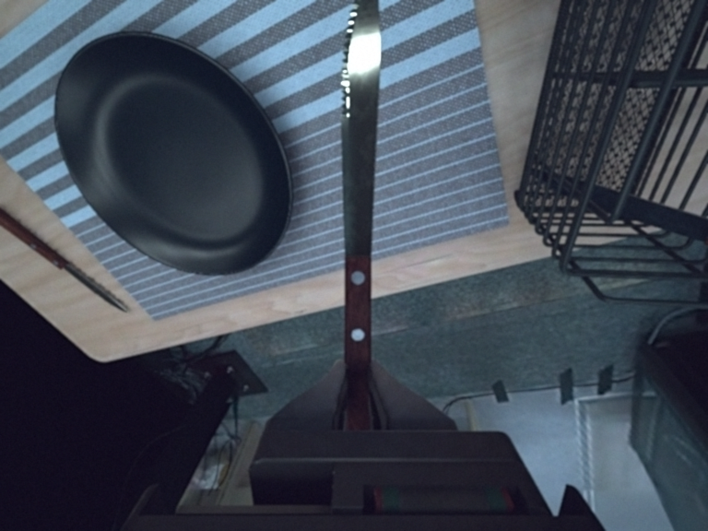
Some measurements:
The knife @ (364, 14) and the black plate @ (217, 144): distance? Reply in plain English.

Close to 20.5 cm.

Which one is farther, camera-wise: the spot at (549, 279) or the spot at (153, 107)? Reply in plain English.

That would be the spot at (549, 279).

What depth would a depth sensor at the camera report for the knife @ (364, 14)? Reply in plain English.

It's 12.0 cm away.

How far is the black wire cutlery basket @ (638, 166) away from the spot at (445, 471)? Reply in plain English.

I get 13.4 cm.

Under 3 cm from the camera, the spot at (445, 471)?

no

What depth would a depth sensor at the camera report for the black wire cutlery basket @ (638, 166)? Reply in plain English.

It's 12.7 cm away.

